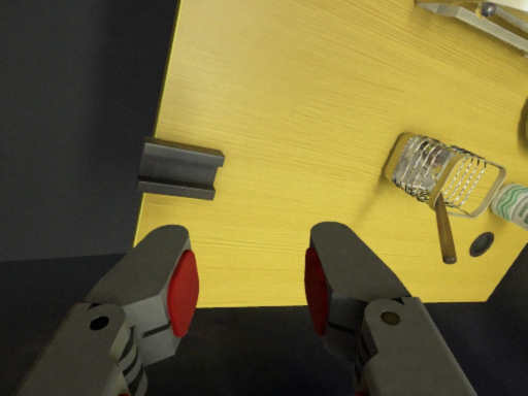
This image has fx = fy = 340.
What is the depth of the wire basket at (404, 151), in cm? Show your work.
Real size: about 14.0 cm
Opposite edges: (392, 153), (491, 198)
Size in pixels = sqrt((491 - 392)^2 + (198 - 153)^2) = 109 px
Depth = focal length * real size / size in pixels = 340 * 14.0 / 109 = 43.7 cm
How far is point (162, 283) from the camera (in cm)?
12.7
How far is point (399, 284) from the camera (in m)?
0.123
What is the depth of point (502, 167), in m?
0.430
